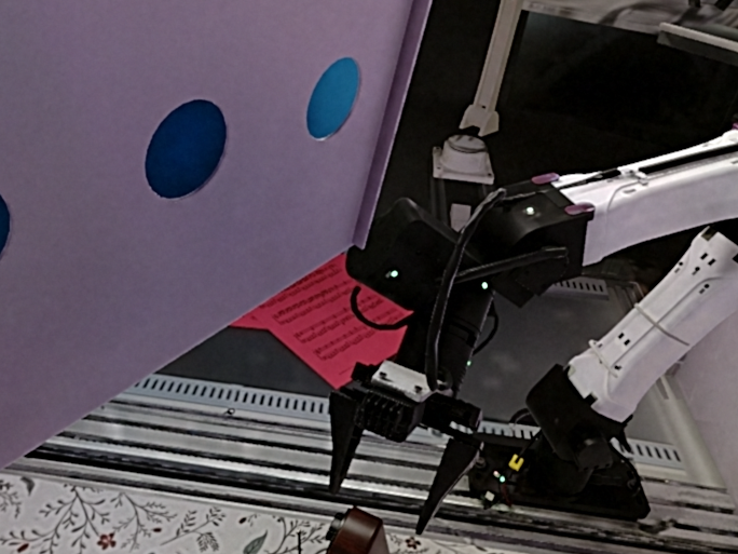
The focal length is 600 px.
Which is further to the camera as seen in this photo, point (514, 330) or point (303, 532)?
point (514, 330)

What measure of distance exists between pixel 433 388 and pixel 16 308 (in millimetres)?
317

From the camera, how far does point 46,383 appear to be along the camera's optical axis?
108mm

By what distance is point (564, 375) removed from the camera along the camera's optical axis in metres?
0.624

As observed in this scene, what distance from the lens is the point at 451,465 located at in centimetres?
43.1

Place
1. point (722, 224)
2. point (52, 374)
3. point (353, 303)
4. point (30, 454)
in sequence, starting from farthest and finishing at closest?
point (30, 454) → point (722, 224) → point (353, 303) → point (52, 374)

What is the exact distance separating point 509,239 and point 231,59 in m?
0.364

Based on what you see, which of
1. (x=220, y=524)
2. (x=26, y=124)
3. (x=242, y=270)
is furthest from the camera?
(x=220, y=524)

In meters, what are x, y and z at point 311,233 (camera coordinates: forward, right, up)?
(0.163, -0.016, 0.012)

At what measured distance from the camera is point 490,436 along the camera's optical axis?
0.749m

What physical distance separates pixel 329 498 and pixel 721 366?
1.724ft

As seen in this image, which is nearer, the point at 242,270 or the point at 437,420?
the point at 242,270

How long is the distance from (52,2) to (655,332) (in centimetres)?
59.0

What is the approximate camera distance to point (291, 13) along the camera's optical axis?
0.364 ft

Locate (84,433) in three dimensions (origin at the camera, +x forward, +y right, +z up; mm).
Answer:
(689, -338, -186)

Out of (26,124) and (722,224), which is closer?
(26,124)

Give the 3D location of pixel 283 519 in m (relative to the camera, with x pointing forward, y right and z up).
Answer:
(0.630, -0.092, -0.260)

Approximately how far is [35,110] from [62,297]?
0.035 metres

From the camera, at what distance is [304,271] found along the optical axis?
172 millimetres

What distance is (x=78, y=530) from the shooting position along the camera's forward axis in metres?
0.591

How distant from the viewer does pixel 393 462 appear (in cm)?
71.8

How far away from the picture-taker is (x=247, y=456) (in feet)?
2.268

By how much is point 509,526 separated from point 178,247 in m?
0.667
